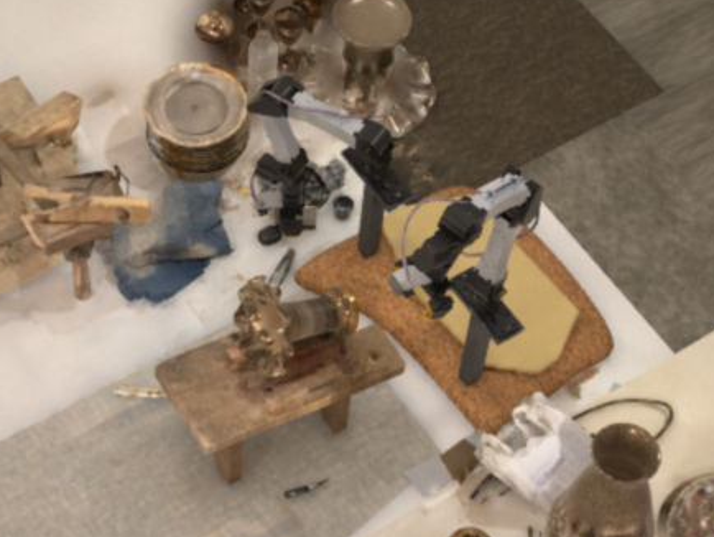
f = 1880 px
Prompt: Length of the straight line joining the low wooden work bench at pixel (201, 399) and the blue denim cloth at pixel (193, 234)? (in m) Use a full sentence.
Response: From the low wooden work bench at pixel (201, 399) to the blue denim cloth at pixel (193, 234) it is 0.7 meters.

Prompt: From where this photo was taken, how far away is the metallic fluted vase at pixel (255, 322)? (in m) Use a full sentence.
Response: By my estimate, the metallic fluted vase at pixel (255, 322) is 4.4 meters from the camera.

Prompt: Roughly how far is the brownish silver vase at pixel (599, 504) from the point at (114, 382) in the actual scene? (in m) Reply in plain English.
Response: Straight-line distance, the brownish silver vase at pixel (599, 504) to the point at (114, 382): 1.4 meters.

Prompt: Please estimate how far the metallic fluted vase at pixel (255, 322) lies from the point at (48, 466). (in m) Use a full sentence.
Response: The straight-line distance between the metallic fluted vase at pixel (255, 322) and the point at (48, 466) is 0.7 meters.

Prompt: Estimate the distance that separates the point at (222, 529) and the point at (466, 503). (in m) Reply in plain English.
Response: Straight-line distance, the point at (222, 529) to the point at (466, 503): 0.6 meters.

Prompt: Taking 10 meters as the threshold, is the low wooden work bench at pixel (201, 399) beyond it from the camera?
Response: No.

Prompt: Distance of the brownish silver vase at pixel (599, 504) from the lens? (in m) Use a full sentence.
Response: The brownish silver vase at pixel (599, 504) has a depth from the camera of 4.1 meters.

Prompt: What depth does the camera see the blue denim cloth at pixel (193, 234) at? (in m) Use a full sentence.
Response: The camera is separated from the blue denim cloth at pixel (193, 234) by 5.0 meters.

